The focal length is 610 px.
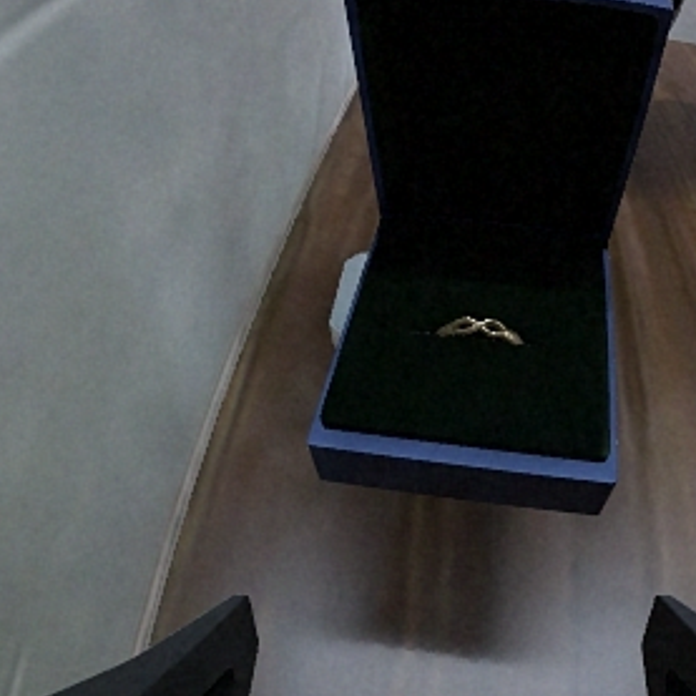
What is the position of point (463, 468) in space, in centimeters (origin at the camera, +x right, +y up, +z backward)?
(2.0, -2.1, -10.5)

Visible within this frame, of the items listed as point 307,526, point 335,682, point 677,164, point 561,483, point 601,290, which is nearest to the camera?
point 561,483

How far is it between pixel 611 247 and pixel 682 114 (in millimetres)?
187

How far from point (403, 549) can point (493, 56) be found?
0.475 ft

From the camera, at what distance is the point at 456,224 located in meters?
0.144

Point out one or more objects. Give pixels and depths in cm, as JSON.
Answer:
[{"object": "dark blue ring box", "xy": [461, 154], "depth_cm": 14.0}]

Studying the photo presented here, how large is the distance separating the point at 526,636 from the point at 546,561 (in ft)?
0.086

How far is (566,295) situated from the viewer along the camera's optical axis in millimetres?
124

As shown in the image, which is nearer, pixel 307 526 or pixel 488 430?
pixel 488 430

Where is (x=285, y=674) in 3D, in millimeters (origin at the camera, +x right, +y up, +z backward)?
(-21, -96, -163)

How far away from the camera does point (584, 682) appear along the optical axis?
148 millimetres

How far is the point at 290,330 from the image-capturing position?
0.258 m

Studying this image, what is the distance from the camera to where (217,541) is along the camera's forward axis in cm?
19.6

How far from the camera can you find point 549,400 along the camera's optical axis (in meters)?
0.107

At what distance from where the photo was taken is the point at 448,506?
0.638 ft

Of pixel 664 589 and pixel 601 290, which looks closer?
pixel 601 290

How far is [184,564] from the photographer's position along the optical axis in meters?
0.192
